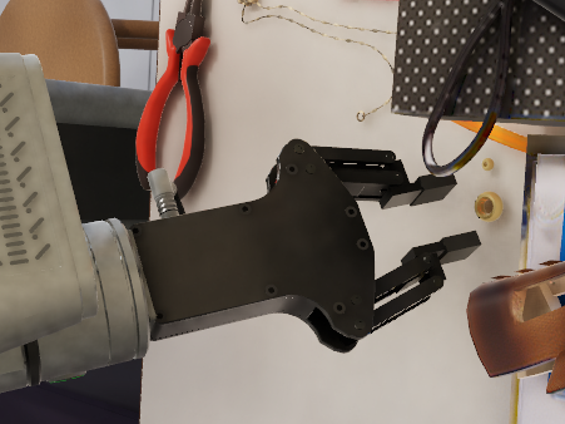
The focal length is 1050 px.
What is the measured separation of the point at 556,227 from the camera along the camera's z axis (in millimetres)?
391

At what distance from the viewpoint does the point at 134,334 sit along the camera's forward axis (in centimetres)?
39.5

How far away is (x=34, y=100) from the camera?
0.331m

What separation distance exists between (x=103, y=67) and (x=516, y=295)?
1166 mm

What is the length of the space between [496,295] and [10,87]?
0.181m

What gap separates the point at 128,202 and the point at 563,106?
2.407 feet

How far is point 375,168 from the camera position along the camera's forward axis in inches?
18.68

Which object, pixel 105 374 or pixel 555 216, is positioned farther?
pixel 105 374

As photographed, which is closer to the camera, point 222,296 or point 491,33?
point 491,33

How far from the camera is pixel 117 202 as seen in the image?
103.5cm

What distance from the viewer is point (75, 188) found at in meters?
1.001

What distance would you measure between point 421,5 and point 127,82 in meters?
1.901

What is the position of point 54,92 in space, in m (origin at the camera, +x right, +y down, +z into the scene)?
(-0.210, -0.110, 0.981)

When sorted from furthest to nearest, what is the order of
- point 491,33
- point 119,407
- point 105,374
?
point 105,374
point 119,407
point 491,33

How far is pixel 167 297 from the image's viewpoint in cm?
40.7

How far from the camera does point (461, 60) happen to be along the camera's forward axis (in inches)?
14.87

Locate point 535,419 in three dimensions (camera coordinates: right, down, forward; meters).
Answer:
(0.097, 0.079, 0.399)

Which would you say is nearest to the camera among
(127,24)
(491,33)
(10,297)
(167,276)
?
(10,297)

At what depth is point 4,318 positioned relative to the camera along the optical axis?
0.303 m

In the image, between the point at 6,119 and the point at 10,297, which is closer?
the point at 10,297

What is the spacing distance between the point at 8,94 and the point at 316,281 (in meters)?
0.152

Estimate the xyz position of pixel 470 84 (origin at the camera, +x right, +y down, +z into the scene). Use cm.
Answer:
(6.8, -4.6, 38.0)

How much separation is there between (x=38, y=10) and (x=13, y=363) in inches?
50.16
